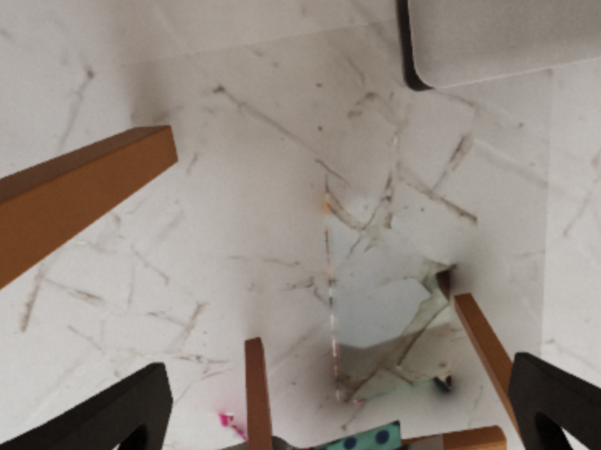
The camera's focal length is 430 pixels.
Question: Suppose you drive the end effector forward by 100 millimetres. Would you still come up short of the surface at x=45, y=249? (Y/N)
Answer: Y

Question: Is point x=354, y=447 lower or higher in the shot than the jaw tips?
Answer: lower

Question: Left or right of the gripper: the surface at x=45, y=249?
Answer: left

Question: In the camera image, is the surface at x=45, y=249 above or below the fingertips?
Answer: above

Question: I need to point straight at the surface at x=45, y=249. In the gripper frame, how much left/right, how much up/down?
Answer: 295 millimetres left; 107 millimetres down

